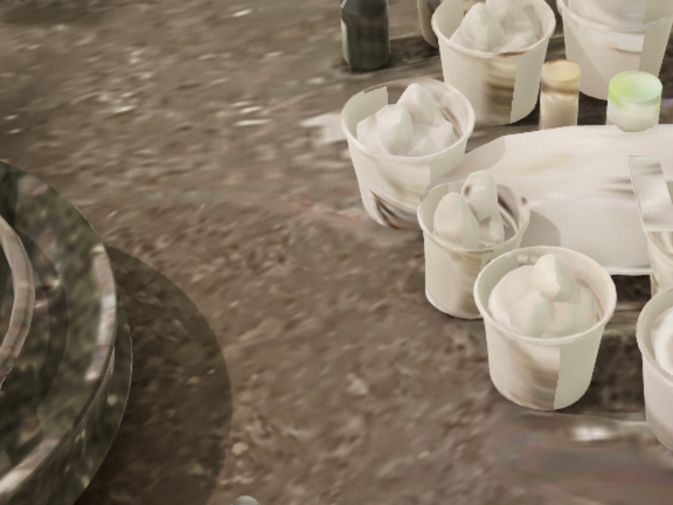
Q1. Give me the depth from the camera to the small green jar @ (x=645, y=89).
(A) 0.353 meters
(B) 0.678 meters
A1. (B)

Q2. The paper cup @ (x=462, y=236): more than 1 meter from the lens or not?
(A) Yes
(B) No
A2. (B)

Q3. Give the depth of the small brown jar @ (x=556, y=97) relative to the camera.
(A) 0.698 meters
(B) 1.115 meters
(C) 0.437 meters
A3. (A)

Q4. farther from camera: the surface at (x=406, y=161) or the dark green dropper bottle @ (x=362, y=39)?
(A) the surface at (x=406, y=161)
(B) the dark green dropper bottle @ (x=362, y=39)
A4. (B)

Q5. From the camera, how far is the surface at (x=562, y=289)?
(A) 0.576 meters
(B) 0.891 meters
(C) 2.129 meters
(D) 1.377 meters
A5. (A)

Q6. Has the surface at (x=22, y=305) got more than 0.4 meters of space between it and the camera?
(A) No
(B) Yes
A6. (B)

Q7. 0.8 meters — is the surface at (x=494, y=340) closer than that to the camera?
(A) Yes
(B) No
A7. (A)

